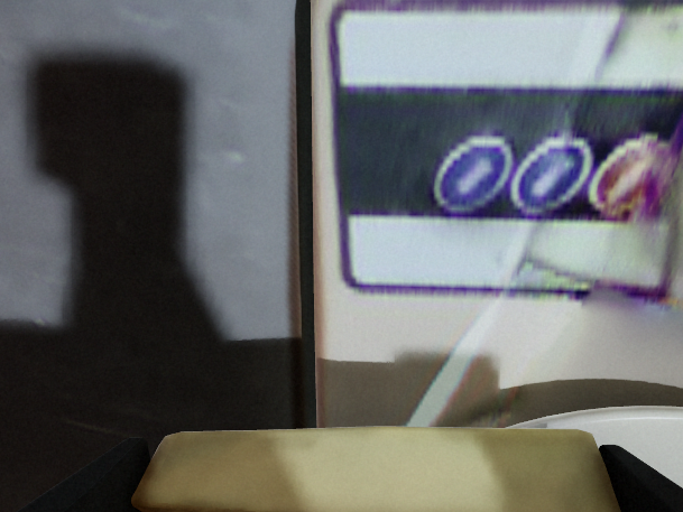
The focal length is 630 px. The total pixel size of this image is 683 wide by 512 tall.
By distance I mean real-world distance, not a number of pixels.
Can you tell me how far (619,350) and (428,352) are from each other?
42mm

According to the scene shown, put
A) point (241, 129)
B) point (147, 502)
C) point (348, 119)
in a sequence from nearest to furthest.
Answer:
1. point (147, 502)
2. point (348, 119)
3. point (241, 129)

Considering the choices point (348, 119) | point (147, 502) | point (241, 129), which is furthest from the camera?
point (241, 129)

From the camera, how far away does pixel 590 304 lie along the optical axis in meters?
0.134

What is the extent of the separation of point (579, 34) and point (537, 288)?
51 mm

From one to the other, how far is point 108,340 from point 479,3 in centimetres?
12.7

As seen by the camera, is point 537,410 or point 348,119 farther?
point 537,410

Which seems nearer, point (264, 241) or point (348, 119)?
point (348, 119)

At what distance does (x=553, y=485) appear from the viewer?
0.319 feet

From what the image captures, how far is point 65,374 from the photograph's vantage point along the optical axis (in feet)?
0.591

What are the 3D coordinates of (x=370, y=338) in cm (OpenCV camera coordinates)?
(0.7, 1.9, 14.3)

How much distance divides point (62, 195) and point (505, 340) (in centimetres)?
11.1

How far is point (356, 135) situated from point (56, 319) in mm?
103

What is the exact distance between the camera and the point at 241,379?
175 millimetres

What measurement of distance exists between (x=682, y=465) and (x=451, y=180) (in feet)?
0.242

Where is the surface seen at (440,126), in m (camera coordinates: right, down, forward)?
(0.019, -0.025, 0.121)

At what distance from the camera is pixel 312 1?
4.56 inches

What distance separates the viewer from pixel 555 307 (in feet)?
0.444

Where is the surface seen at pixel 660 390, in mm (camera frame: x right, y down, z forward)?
(72, 30, 142)

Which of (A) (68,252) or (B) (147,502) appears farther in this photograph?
(A) (68,252)

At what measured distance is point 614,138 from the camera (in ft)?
0.390

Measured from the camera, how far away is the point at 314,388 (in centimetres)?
17.4

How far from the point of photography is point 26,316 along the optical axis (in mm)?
172
